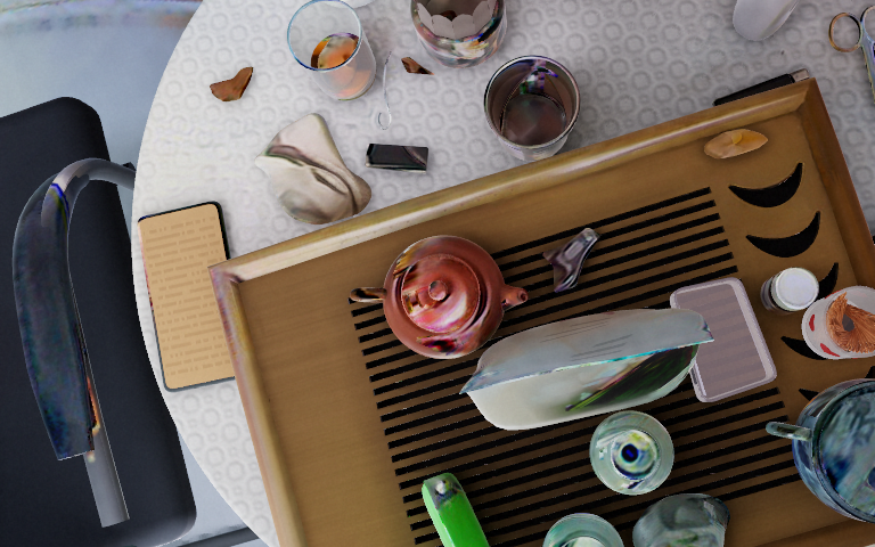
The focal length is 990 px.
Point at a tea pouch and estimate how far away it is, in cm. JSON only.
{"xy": [533, 388], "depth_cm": 58.1}
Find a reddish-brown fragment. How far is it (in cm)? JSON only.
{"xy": [229, 87], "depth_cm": 83.1}
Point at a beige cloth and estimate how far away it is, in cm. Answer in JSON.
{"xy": [302, 150], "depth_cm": 81.2}
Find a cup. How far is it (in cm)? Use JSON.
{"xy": [539, 114], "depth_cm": 79.9}
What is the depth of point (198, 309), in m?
0.808
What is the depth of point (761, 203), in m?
0.738
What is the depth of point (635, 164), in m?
0.729
